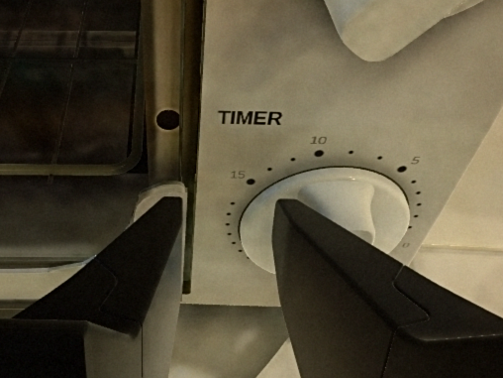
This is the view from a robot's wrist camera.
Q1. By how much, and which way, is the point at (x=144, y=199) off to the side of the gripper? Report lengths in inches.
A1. left by 0.7 inches

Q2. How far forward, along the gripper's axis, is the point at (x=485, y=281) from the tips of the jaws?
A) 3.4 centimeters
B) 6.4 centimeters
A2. B

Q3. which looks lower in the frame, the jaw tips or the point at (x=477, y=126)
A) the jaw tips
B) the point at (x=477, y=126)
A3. A

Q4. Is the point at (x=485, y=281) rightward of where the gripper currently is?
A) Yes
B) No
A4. A

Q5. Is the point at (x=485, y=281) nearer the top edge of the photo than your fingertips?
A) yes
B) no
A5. B

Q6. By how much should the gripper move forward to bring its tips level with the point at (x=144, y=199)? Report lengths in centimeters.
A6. 1.3 centimeters

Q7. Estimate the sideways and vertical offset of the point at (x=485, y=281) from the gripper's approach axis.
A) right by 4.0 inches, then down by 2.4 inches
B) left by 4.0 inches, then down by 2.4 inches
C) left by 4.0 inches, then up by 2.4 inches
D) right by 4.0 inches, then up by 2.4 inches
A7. A

